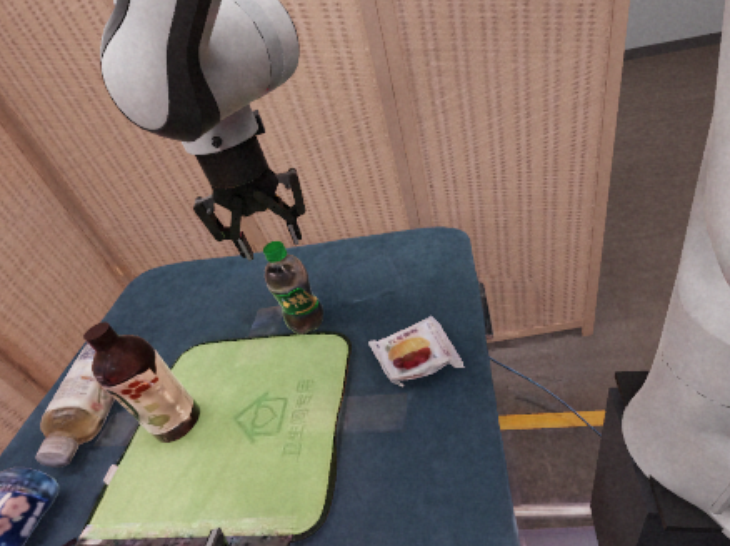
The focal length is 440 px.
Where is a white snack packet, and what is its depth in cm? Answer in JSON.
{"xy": [415, 350], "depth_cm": 59.5}
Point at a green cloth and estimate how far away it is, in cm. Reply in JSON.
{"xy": [255, 468], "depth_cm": 53.4}
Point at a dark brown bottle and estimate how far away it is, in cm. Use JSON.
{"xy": [142, 392], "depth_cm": 52.6}
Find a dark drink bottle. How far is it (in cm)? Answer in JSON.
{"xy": [290, 295], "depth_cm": 64.5}
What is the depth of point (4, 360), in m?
0.993
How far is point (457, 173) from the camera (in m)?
1.092
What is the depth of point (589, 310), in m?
1.398
